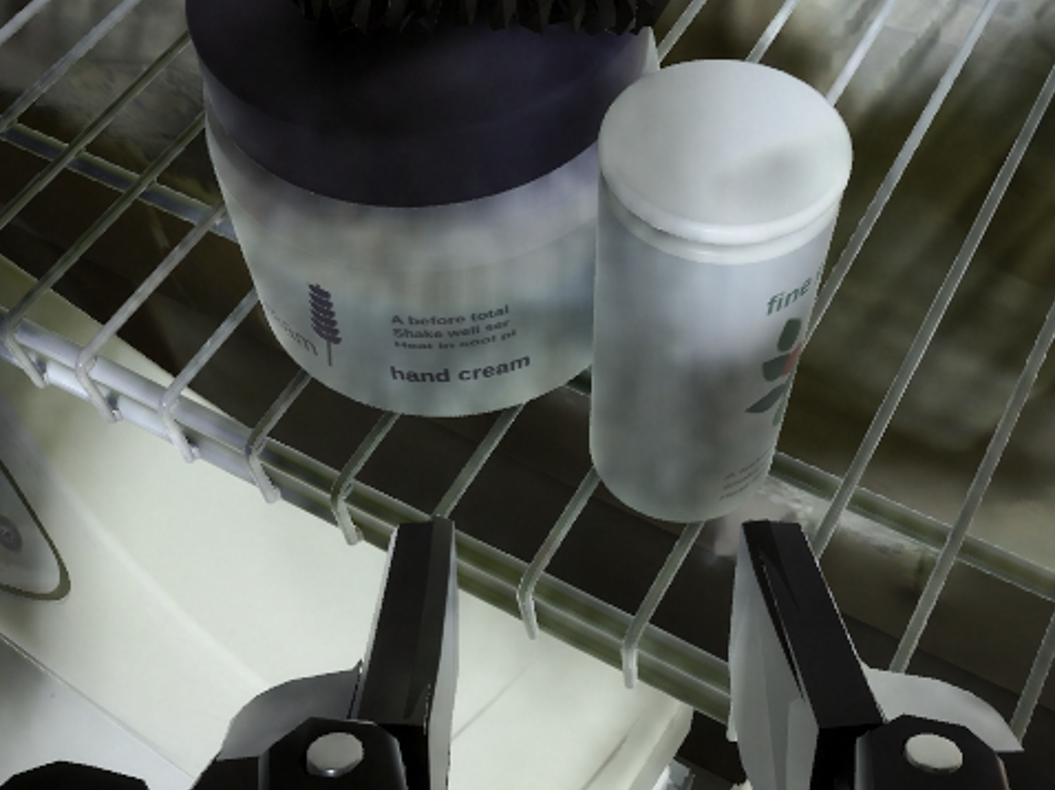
the white jar at (471, 347)/the white cylindrical container at (755, 241) farther from lens: The white jar
width (the white cylindrical container at (755, 241)): 3.9 centimeters
